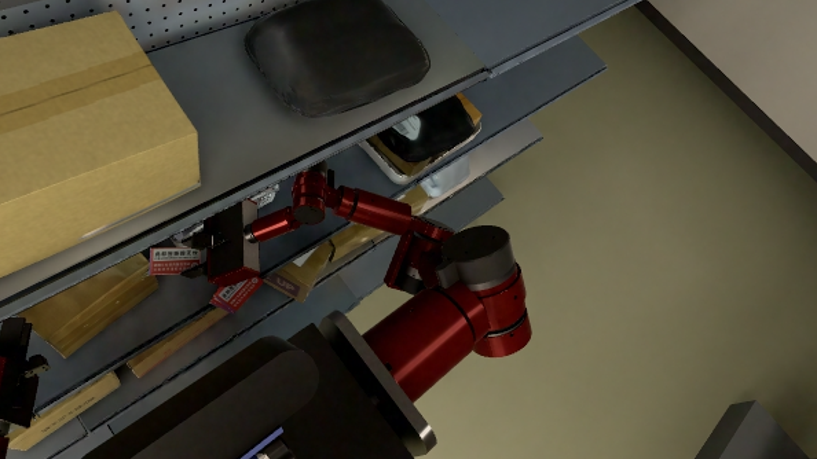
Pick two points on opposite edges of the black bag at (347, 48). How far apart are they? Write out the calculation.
Actual size ~ 26.6 cm
Opposite edges: (264, 76), (408, 28)
Size in the image = sqrt((408 - 264)**2 + (76 - 28)**2) = 152 px
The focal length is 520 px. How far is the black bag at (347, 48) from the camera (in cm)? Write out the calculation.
Distance from the camera = focal length * actual size / size in the image = 520 * 26.6 / 152 = 91.0 cm
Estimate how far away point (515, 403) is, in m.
2.33
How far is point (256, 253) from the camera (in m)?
0.94
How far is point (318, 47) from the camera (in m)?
0.83
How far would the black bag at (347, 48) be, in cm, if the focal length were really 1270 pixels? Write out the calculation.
Distance from the camera = focal length * actual size / size in the image = 1270 * 26.6 / 152 = 222.2 cm
